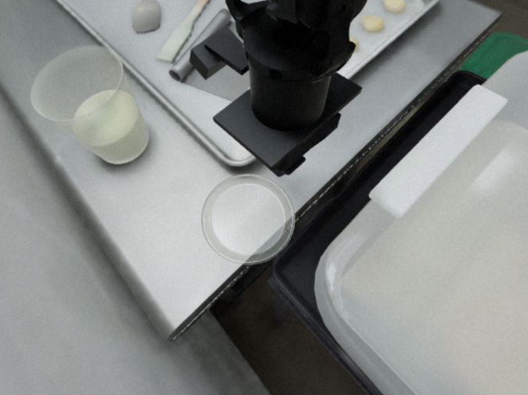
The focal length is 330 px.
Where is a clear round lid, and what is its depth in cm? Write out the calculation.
Location: (261, 220)
Edge pixels: (201, 219), (295, 219)
Apparent size = 295 - 201 = 94 px
Actual size ≈ 11.6 cm
Depth = focal length * actual size / apparent size = 330 * 11.6 / 94 = 40.7 cm
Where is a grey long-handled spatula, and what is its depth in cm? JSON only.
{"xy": [142, 11], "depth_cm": 63.6}
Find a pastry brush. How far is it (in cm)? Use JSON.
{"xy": [168, 46], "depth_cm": 57.6}
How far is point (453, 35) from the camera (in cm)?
50.8
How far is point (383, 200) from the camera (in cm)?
28.5
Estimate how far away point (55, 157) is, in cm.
51.3
